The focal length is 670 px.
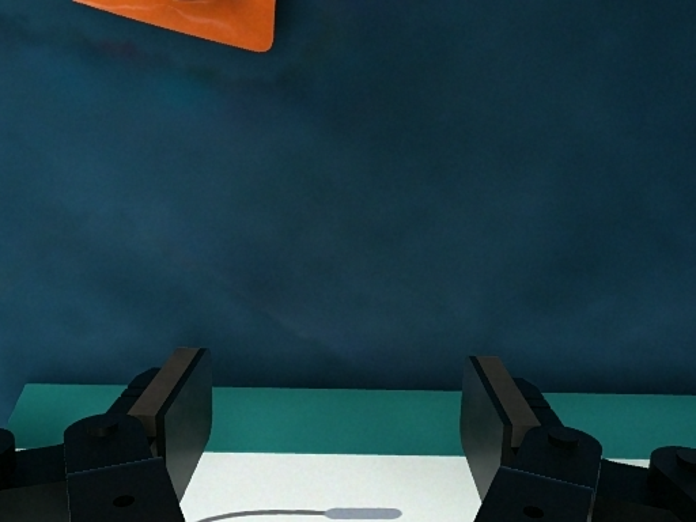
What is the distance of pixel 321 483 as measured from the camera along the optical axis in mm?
171

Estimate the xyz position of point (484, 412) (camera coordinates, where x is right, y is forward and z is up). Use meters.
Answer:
(0.027, 0.130, -0.030)

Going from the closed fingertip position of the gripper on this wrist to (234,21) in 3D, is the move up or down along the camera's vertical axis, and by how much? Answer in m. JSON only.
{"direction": "up", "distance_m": 0.069}

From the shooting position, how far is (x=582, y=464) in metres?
0.101

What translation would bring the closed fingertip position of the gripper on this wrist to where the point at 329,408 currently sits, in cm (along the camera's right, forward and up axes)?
(-0.2, 2.1, -0.8)

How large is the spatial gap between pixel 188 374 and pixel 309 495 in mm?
62

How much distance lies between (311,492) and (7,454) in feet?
0.296

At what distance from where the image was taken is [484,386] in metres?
0.131

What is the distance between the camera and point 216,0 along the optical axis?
0.101 m

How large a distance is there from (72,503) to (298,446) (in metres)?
0.089

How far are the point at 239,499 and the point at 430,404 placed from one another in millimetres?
56

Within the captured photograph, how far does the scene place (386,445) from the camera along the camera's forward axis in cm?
16.5

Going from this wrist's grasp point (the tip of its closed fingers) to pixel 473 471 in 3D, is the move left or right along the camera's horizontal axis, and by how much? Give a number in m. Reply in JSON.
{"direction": "right", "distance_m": 0.029}

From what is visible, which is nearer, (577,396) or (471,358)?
(471,358)

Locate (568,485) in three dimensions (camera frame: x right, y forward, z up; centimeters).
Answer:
(2.8, 8.6, -2.9)

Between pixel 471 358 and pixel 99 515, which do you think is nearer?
pixel 99 515

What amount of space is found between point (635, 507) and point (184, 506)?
4.77 inches

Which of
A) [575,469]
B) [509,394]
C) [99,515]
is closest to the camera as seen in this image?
[99,515]

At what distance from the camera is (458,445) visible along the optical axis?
0.543ft

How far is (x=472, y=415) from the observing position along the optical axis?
0.142 m

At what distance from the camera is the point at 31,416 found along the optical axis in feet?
0.554

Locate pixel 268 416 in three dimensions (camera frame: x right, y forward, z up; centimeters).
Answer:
(-2.0, 17.1, -4.0)

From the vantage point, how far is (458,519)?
7.23 inches

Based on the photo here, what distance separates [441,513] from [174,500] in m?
0.118

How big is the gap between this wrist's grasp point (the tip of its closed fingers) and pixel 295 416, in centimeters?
2.4

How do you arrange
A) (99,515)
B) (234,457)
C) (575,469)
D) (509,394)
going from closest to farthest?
(99,515), (575,469), (509,394), (234,457)

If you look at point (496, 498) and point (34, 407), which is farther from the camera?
point (34, 407)
